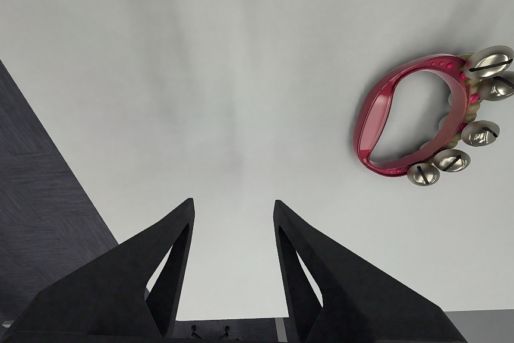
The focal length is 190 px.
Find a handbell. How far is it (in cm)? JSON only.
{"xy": [492, 85], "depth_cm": 12.9}
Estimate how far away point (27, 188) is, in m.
1.169
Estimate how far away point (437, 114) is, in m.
0.171
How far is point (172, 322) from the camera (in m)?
0.084
